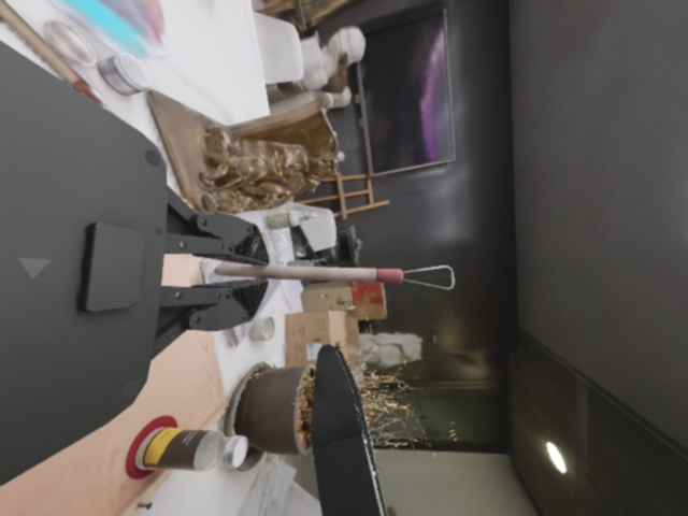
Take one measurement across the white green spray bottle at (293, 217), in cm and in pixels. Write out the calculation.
Actual size ≈ 23.8 cm
Edge pixels: (263, 223), (316, 214)
Size in the image = sqrt((316 - 263)^2 + (223 - 214)^2) = 54 px
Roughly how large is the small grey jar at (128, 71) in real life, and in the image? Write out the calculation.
Actual size ≈ 7.6 cm
Edge pixels: (106, 83), (142, 65)
Size in the image = sqrt((142 - 106)^2 + (83 - 65)^2) = 40 px
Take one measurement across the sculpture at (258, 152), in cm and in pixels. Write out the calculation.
Actual size ≈ 56.7 cm
Edge pixels: (164, 150), (337, 154)
Size in the image = sqrt((337 - 164)^2 + (154 - 150)^2) = 173 px
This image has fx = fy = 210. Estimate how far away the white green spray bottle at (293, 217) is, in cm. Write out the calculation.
Depth = focal length * actual size / size in the image = 210 * 23.8 / 54 = 92.6 cm
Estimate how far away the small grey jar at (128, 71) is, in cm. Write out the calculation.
Depth = focal length * actual size / size in the image = 210 * 7.6 / 40 = 39.9 cm
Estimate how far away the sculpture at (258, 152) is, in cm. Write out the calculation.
Depth = focal length * actual size / size in the image = 210 * 56.7 / 173 = 68.8 cm
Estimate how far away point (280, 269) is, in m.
0.183
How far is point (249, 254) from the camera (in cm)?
14.4
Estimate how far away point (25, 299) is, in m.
0.039
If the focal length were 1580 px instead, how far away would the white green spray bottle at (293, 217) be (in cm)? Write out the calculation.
Depth = focal length * actual size / size in the image = 1580 * 23.8 / 54 = 696.4 cm
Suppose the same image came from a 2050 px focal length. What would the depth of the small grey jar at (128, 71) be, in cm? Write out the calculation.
Depth = focal length * actual size / size in the image = 2050 * 7.6 / 40 = 389.5 cm
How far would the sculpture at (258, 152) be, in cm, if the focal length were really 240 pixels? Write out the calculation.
Depth = focal length * actual size / size in the image = 240 * 56.7 / 173 = 78.7 cm
